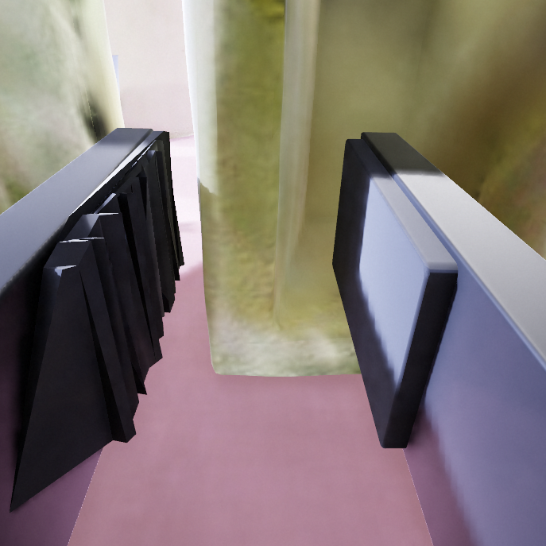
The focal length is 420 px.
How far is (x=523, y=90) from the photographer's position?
0.076 m

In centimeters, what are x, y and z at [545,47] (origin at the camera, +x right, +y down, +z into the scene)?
(4.6, -3.8, 7.1)

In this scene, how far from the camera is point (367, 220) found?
0.060 metres

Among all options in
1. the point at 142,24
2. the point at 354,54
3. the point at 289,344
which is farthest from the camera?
the point at 142,24

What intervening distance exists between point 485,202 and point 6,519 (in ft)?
0.300

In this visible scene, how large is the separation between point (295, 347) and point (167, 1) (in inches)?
9.97

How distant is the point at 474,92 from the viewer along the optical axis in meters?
0.088

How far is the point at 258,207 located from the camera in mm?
64

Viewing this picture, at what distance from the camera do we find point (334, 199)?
0.124 metres

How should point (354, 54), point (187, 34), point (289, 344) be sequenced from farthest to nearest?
1. point (354, 54)
2. point (289, 344)
3. point (187, 34)

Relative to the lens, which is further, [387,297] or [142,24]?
[142,24]

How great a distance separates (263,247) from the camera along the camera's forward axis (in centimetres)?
6.7

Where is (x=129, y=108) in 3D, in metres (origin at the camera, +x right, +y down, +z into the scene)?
(-0.089, -0.102, 0.263)

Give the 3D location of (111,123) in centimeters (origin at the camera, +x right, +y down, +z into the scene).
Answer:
(-3.9, -3.7, 10.4)

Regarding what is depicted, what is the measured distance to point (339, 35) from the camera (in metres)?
0.104

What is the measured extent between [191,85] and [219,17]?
1.0 centimetres

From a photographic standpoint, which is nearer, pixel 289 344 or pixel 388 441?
pixel 388 441

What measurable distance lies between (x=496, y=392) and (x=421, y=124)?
9.1 cm

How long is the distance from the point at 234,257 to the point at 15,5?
2.40 inches

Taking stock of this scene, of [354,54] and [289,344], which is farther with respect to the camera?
[354,54]

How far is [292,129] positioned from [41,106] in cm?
5.1

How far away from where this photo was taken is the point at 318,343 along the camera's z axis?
0.255 feet

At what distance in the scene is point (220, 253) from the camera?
0.224 ft
